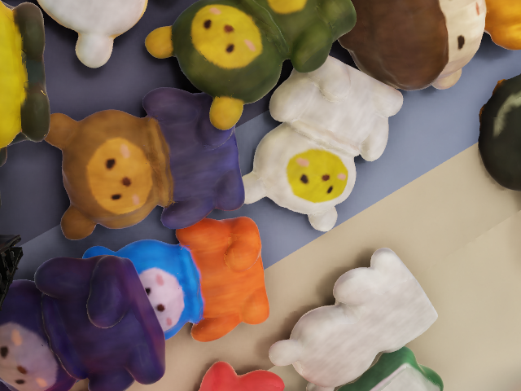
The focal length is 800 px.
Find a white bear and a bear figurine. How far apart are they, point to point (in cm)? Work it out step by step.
White bear: pixel (308, 160), depth ~ 24.4 cm
Bear figurine: pixel (182, 164), depth ~ 23.2 cm
Offset across the image ~ 3.7 cm
Depth offset = 24.4 - 23.2 = 1.2 cm
Distance = sqrt(offset across the image**2 + depth offset**2) = sqrt(3.7**2 + 1.2**2) = 3.9 cm
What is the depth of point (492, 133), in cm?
28.0
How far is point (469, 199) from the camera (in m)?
0.29
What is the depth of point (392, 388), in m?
0.27
